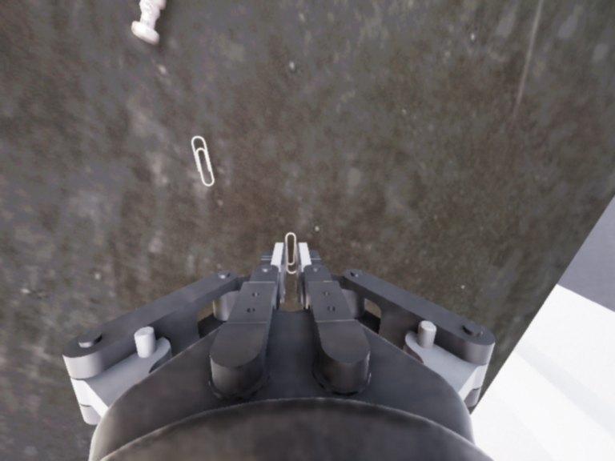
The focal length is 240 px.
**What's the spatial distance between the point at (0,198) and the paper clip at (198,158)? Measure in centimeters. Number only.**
12.4

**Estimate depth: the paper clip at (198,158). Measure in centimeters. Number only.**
14.4

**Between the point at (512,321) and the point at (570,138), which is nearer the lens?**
point at (570,138)

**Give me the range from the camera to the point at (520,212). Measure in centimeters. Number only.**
16.9

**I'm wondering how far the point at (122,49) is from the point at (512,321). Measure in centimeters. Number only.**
32.1

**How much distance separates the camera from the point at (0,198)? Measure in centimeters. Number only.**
14.8

